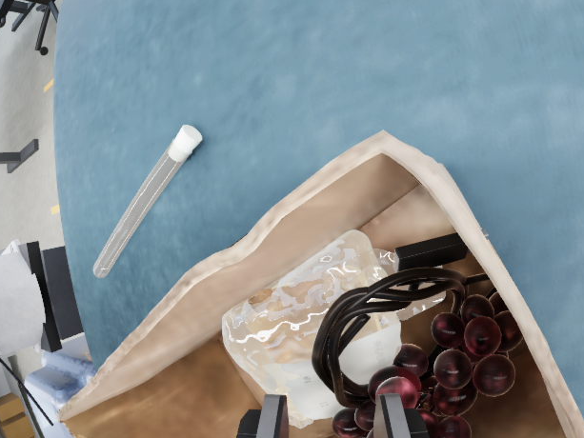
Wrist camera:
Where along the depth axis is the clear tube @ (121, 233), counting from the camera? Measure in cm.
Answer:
~33.0 centimetres
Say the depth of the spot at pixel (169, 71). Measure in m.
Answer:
~0.307 metres
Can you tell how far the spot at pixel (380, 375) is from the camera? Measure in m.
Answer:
~0.169 metres
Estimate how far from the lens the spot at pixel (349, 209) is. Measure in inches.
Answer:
~4.4 inches
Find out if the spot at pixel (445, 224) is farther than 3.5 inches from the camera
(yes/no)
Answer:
Yes
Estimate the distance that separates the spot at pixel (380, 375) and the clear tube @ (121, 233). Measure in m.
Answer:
~0.271 metres
